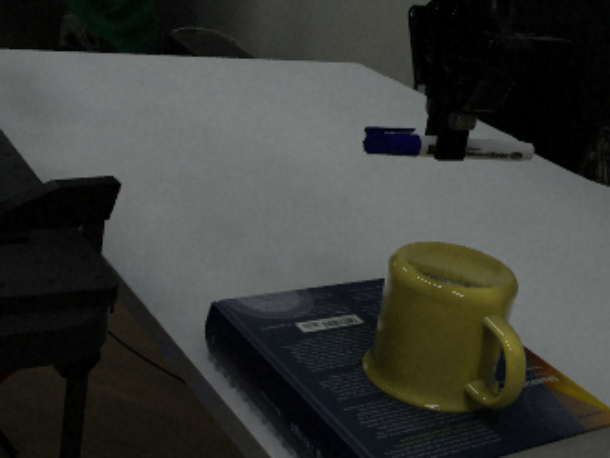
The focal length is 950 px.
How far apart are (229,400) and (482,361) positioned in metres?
0.184

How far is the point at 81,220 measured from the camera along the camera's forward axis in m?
0.653

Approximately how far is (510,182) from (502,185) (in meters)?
0.027

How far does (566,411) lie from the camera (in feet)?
2.109

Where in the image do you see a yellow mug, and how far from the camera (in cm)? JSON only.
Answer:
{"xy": [413, 354], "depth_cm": 61.4}

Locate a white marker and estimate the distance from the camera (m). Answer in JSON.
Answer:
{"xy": [526, 152], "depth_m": 0.678}

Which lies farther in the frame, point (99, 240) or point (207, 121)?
point (207, 121)

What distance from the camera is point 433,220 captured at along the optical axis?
1094 millimetres

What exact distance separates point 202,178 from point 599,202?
544 millimetres

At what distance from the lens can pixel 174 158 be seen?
1157mm

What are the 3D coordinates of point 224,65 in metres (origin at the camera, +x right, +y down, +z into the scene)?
(-0.142, -0.289, 1.676)

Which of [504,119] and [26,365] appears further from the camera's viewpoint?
[504,119]

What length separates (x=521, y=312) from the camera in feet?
2.932

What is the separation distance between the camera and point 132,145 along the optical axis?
1.178 metres

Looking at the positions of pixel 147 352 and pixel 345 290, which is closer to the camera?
pixel 345 290

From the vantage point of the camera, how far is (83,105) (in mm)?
1306

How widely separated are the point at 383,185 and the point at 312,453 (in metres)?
0.625

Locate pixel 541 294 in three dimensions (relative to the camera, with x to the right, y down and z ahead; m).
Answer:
(0.238, 0.066, 0.942)

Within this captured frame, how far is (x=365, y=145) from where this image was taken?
0.644 metres
